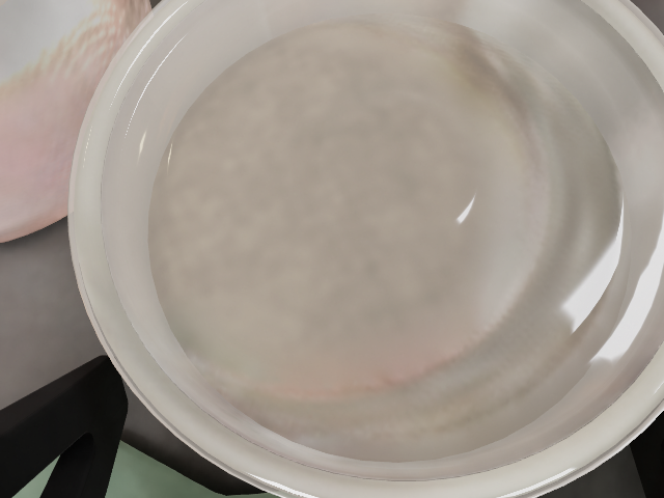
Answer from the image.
> Estimate the distance between the camera and the spot at column 21, row 4. I need it in cm. Reply in plain English.
Somewhere near 10.1 cm.
> Estimate the distance between the camera and the spot at column 6, row 60. I need it in cm. Reply in plain English.
Somewhere near 10.6 cm.
> Estimate the distance between the camera and the spot at column 35, row 85. I need it in cm. Reply in plain English.
Somewhere near 11.6 cm.
> Estimate the distance between the camera and the spot at column 5, row 63. I need it in cm. Reply in plain English.
Somewhere near 10.6 cm.
> Estimate the distance between the camera and the spot at column 131, row 453. I need it in cm. Reply in plain English.
Somewhere near 13.9 cm.
> Estimate the distance between the camera and the spot at column 60, row 425. I need it in cm. Reply in plain English.
Somewhere near 8.9 cm.
